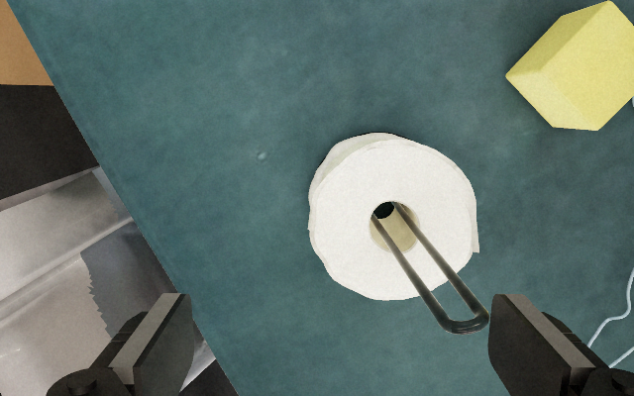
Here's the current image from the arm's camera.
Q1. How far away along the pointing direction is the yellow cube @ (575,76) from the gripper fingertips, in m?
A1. 0.246 m

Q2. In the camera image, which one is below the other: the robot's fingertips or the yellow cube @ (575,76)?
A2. the robot's fingertips

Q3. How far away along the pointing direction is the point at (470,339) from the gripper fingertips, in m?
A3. 0.314 m

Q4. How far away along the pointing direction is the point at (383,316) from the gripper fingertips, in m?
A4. 0.313 m

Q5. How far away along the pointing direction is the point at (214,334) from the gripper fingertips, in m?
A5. 0.310 m

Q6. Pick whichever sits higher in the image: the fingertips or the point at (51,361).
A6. the fingertips

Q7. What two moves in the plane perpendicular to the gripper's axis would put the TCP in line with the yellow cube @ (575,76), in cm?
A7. 19.6 cm to the right and 7.4 cm up

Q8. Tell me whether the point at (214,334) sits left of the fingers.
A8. yes

